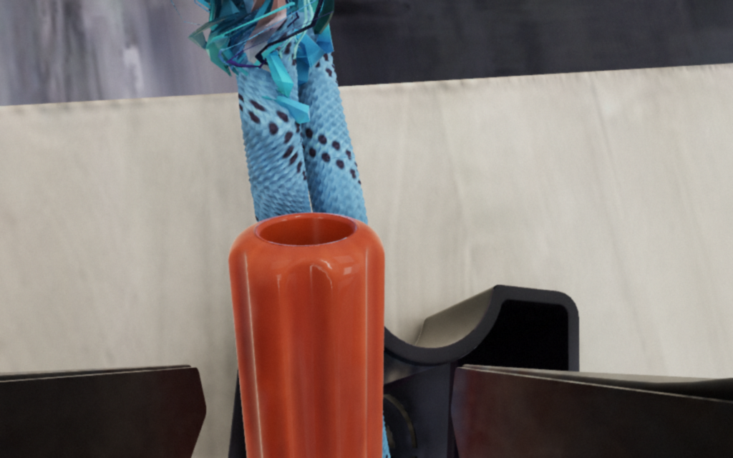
Compared with the jaws, the blue rope near 277,111 is off to the left.
To center the spot at 732,84 on the tool axis, the gripper moves 205 millimeters right and 10 millimeters up.
Straight-line range from the fingertips to the spot at 653,226: 207 millimeters.
For the jaws to point directly at the blue rope near 277,111, the camera frame direction is up.
